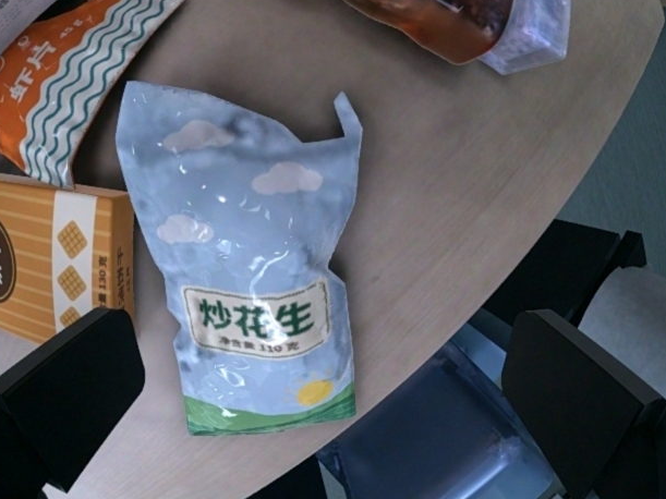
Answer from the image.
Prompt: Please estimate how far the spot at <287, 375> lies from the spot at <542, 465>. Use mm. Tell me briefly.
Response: Just about 343 millimetres.

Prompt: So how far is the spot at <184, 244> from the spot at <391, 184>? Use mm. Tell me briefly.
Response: Roughly 108 millimetres in a straight line.

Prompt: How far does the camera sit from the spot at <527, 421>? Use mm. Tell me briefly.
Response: Roughly 51 millimetres from the viewpoint.

